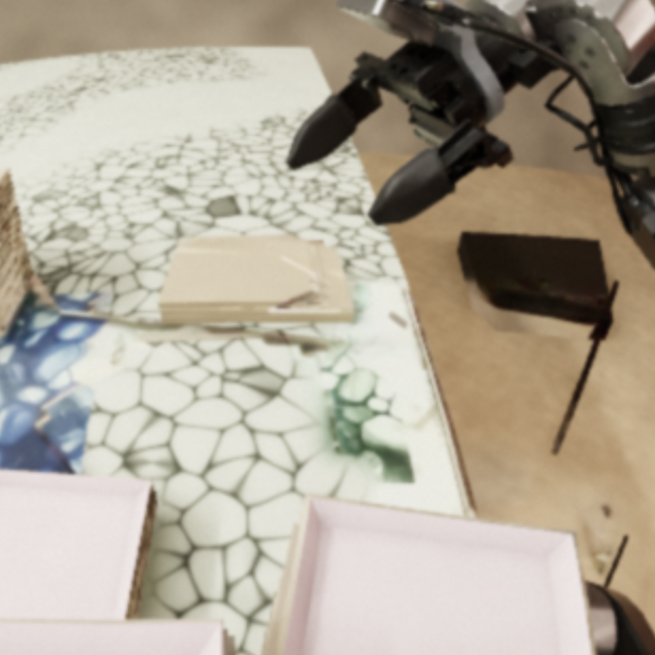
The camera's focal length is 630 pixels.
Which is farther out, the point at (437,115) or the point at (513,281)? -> the point at (513,281)
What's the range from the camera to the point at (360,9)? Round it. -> ~11 in
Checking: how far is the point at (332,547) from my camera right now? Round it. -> ~8 in
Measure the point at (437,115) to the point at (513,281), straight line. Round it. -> ~65 in
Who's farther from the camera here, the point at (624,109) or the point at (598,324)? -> the point at (598,324)
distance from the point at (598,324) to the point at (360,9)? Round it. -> ~69 in
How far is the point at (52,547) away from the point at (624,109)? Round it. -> ~16 in
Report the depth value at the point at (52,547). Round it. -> ~11 in
